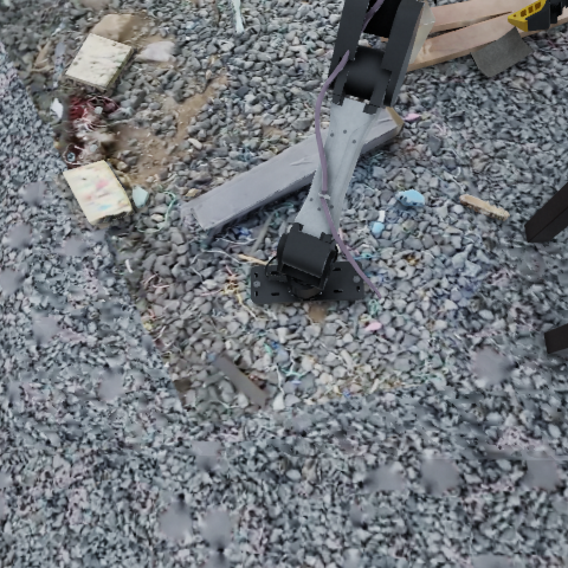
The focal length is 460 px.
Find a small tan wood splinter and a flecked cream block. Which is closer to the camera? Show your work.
Small tan wood splinter: at (488, 211), depth ≈ 81.2 cm
Flecked cream block: at (98, 185), depth ≈ 94.7 cm
Comparison: 81.2 < 94.7
Closer to the camera: small tan wood splinter
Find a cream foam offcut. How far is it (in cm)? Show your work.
Pixel: (96, 58)
Edges: (86, 83), (113, 40)
Size in pixels = √((113 − 86)² + (83 − 40)²) = 51 px
Real size ≈ 12.2 cm
Depth = focal length × real size ÷ size in pixels = 460 × 12.2 ÷ 51 = 110.0 cm
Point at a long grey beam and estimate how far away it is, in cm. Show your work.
Pixel: (268, 182)
Edges: (252, 174), (269, 204)
Size in pixels = √((269 − 252)² + (204 − 174)²) = 34 px
Real size ≈ 6.5 cm
Depth = focal length × real size ÷ size in pixels = 460 × 6.5 ÷ 34 = 87.9 cm
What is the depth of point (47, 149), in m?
1.024
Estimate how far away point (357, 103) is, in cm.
61.3
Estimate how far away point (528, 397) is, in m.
0.732
